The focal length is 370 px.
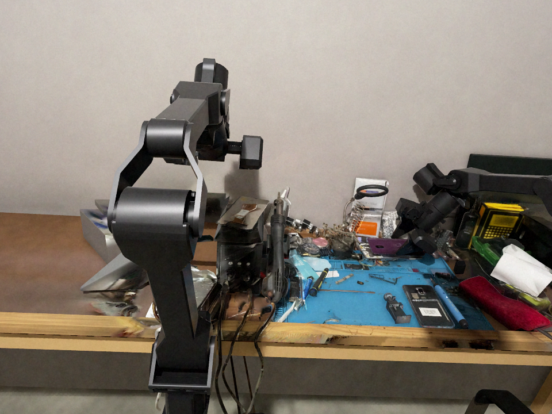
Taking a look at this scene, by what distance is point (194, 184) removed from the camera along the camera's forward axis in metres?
1.043

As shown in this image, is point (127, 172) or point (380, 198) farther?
point (380, 198)

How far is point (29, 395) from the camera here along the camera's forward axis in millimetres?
1391

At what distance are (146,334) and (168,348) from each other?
0.796 ft

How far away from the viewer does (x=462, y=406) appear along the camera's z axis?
145.8 centimetres

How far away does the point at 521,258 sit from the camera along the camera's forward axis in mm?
865

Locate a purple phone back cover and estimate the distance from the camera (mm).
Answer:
(391, 249), 1009 mm

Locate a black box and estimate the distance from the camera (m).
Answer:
[251,236], 0.771 m

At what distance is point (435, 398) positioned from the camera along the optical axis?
148.3 centimetres

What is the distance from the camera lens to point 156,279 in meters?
0.396

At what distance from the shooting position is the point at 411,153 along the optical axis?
1008 mm

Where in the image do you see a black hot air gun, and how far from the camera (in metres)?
[275, 270], 0.785 metres

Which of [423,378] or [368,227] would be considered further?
[423,378]

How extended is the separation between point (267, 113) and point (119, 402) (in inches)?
47.17

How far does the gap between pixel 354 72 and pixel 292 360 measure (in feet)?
3.349

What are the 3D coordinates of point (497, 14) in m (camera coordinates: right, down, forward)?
(0.511, -0.446, 0.853)

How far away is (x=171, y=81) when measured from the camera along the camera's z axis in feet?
3.000

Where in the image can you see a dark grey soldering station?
(242, 266)

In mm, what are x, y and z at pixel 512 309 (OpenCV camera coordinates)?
(504, 217, 790)

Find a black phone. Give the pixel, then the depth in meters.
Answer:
(433, 314), 0.808 meters

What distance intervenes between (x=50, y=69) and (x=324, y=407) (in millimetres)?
1415

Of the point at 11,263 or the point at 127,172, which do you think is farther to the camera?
the point at 11,263
